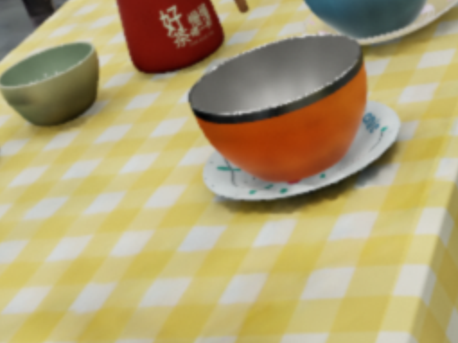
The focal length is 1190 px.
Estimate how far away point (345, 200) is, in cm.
76.0
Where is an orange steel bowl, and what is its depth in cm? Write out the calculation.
Pixel: (255, 124)
Edge pixels: (206, 137), (366, 84)
Apparent size = sqrt((366 - 206)**2 + (137 - 84)**2) = 169 px
Real size ~ 11.1 cm
Depth = focal length * real size / apparent size = 1190 * 11.1 / 169 = 78.2 cm
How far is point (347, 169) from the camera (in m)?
0.771
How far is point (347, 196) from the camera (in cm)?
76.4
